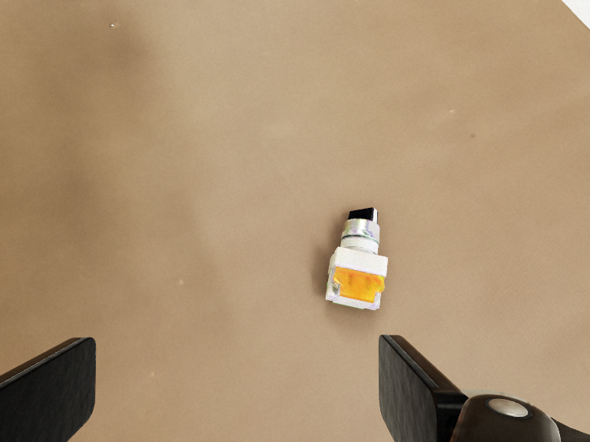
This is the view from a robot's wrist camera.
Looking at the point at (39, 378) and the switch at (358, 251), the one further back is the switch at (358, 251).
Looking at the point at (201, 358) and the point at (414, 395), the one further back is the point at (201, 358).
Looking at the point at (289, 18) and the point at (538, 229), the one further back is the point at (289, 18).
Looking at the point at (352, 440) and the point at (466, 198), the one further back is the point at (466, 198).
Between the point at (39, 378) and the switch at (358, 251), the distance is 203mm.
